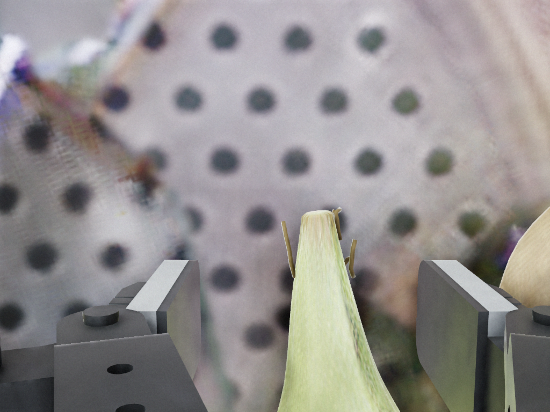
Input: how far between the green corn cob located at (320, 343) and the point at (521, 314)
Answer in cm.
Output: Approx. 4 cm.
Input: i need the depth for the green corn cob located at (320, 343)
Answer in cm.
Output: Approx. 12 cm.
Input: In this picture, how far from the camera is the point at (521, 314) (cm)?
Output: Approx. 9 cm.
Input: Say the depth of the point at (427, 185). Answer in cm.
Output: Approx. 15 cm.
Input: How much distance separates the camera from the point at (209, 195) (cm)?
Output: Approx. 15 cm.
Input: Depth of the point at (202, 13) from the viewer (cm)?
Output: Approx. 15 cm.
Input: I need the actual distance from the point at (427, 185) to the point at (202, 13), not the on-screen one. Answer in cm.
Output: Approx. 7 cm.
